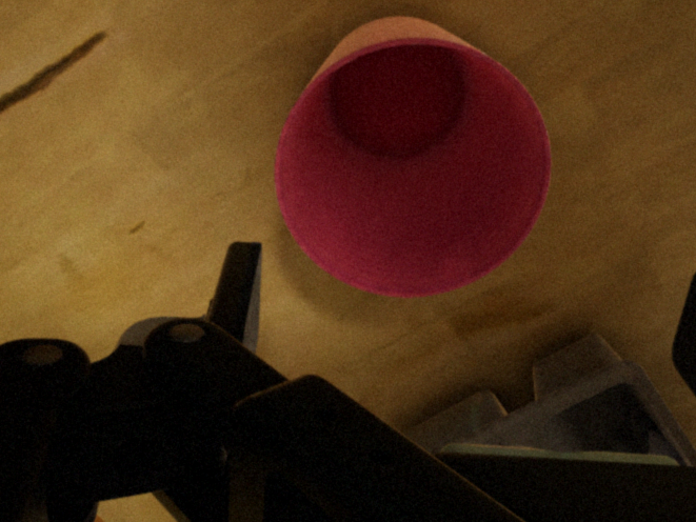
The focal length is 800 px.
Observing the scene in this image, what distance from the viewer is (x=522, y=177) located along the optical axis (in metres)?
0.238

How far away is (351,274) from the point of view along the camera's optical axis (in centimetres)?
23.9

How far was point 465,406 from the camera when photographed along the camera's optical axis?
35.0 centimetres

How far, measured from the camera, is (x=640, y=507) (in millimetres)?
91

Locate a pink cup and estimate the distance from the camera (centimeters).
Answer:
(389,202), 28.2 centimeters

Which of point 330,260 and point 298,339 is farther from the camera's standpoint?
point 298,339

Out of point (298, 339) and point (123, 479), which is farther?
point (298, 339)

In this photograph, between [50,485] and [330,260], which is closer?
[50,485]

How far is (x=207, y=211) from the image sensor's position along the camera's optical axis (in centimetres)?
32.0

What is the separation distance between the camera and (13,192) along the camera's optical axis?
31.6 cm

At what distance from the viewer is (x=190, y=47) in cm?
29.0

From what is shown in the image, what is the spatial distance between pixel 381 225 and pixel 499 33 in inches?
3.30

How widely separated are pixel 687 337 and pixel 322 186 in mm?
134

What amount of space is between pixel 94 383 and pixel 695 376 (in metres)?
0.112

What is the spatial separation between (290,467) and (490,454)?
27 millimetres

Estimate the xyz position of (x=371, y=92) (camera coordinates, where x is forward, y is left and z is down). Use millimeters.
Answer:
(295, -8, -62)

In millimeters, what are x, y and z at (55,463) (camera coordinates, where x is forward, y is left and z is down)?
(106, 39, 27)

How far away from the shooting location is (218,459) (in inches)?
4.64
